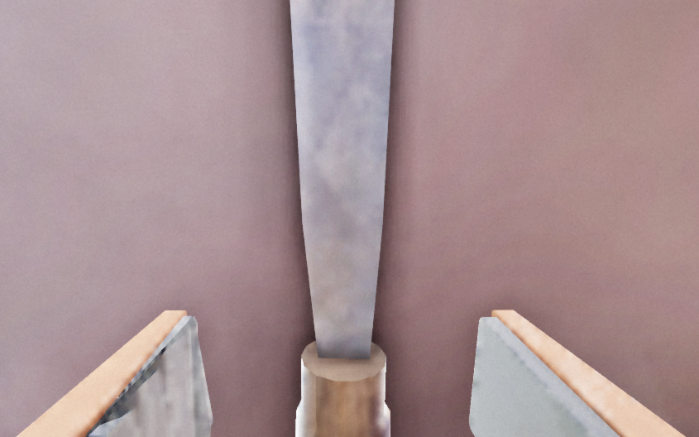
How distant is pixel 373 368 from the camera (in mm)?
82

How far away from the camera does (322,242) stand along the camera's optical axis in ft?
0.268

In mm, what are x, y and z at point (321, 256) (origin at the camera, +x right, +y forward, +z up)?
(-7, 82, -9)

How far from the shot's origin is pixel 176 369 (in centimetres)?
5.6

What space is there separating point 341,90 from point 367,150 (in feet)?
0.047

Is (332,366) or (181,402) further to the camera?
(332,366)

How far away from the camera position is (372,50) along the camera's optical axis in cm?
7.6

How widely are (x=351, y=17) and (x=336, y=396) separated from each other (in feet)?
0.277

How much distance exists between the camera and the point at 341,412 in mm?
78

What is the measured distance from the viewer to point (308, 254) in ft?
0.269

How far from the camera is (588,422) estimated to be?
4.3 cm

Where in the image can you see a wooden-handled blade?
[339, 31]

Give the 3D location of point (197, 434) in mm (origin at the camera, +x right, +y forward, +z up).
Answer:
(-31, 65, -43)

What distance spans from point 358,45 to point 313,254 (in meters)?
0.048

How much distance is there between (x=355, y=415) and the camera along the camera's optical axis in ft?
0.258

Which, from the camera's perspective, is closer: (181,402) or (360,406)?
(181,402)

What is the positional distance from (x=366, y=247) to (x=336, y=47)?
0.150ft
